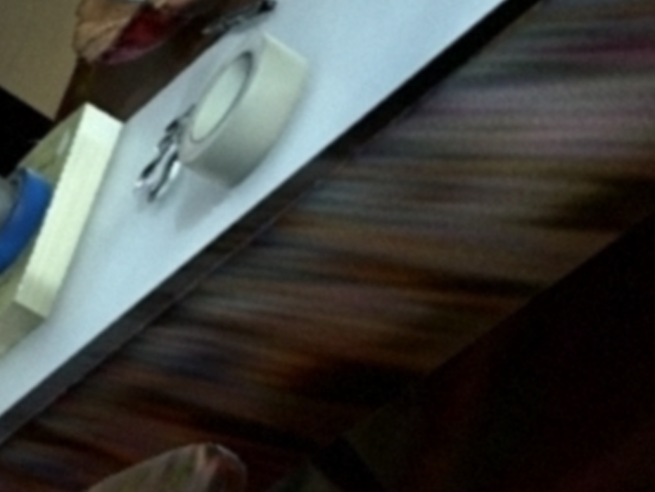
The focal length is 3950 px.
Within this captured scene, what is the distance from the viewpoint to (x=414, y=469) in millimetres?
3461

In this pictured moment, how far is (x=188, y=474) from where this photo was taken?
2227 mm

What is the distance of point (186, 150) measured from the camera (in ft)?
9.550

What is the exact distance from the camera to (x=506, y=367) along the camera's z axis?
3404mm

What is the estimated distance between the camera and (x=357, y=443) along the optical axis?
3.621 metres

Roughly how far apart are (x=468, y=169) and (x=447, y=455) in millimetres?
717

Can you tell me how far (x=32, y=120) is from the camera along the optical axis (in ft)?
11.895

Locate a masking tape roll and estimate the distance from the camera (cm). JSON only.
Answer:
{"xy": [240, 122], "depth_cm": 285.6}

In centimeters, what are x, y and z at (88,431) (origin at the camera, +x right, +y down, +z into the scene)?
(-18.7, 14.5, 309.6)

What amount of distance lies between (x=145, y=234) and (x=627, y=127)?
518 mm

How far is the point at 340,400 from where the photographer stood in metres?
2.978

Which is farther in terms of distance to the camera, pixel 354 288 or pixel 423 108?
pixel 354 288

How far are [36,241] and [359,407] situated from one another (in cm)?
34.7

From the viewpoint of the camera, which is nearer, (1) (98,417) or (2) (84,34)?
(1) (98,417)

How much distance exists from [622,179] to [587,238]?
0.074 metres

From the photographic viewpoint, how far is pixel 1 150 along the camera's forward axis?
3601 millimetres

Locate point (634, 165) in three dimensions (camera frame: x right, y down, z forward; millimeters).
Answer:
(209, -55, 2683)

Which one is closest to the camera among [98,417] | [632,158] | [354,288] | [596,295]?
[632,158]

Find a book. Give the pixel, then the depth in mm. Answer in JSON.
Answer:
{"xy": [70, 172], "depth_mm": 3225}
